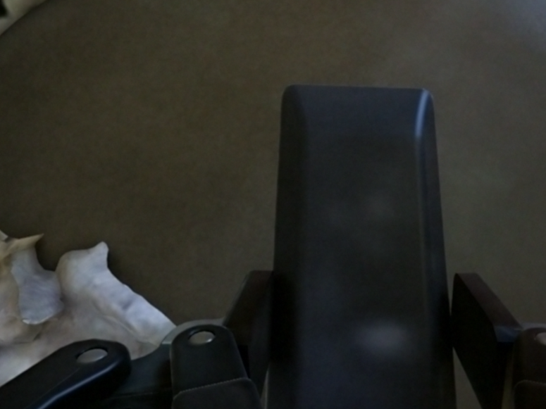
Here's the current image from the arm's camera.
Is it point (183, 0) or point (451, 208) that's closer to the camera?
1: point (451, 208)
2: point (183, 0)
1
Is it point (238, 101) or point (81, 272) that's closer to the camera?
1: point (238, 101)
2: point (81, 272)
2
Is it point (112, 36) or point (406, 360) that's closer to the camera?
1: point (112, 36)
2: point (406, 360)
2
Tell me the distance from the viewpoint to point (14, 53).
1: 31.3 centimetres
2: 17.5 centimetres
1
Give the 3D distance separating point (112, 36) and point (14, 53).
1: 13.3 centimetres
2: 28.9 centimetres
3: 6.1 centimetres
3
